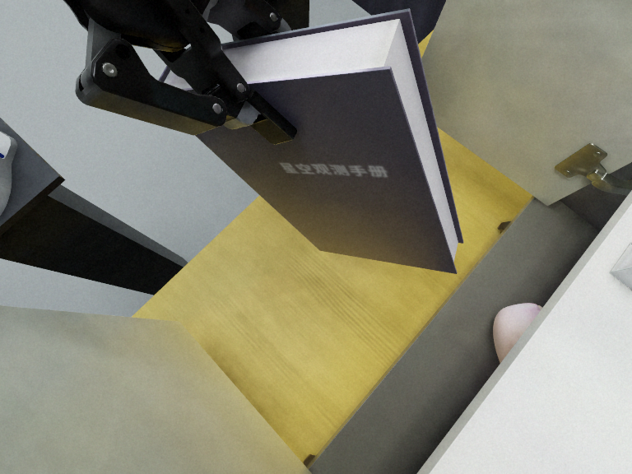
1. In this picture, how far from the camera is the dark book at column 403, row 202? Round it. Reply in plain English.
The distance from the camera to the dark book at column 403, row 202 is 0.26 m.
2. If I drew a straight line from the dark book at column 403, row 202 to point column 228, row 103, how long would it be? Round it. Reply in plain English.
A straight line from the dark book at column 403, row 202 to point column 228, row 103 would be 0.14 m long.
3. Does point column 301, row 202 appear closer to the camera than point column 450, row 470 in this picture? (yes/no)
No
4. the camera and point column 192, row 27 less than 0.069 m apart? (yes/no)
No
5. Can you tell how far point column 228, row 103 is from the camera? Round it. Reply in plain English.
The z-distance from the camera to point column 228, row 103 is 0.19 m.
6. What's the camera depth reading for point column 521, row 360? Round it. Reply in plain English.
The z-distance from the camera to point column 521, row 360 is 0.28 m.
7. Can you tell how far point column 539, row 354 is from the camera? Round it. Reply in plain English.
The camera is separated from point column 539, row 354 by 0.28 m.
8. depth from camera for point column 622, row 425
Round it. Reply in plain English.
The range from the camera to point column 622, row 425 is 0.27 m.
